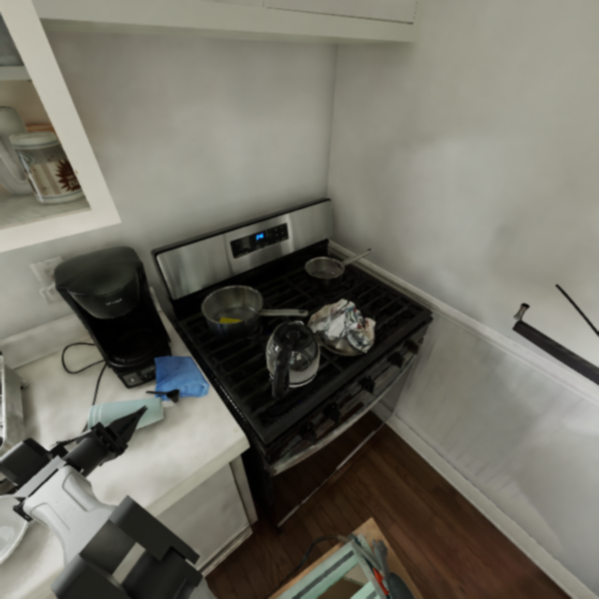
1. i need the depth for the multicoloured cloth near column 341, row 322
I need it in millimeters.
~894 millimetres
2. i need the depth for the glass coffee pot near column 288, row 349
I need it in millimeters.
~728 millimetres
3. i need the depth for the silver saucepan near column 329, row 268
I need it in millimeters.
~1213 millimetres
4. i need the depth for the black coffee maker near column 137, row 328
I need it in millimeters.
~953 millimetres
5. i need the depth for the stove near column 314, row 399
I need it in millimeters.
~780 millimetres
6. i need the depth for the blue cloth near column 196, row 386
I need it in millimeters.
~845 millimetres
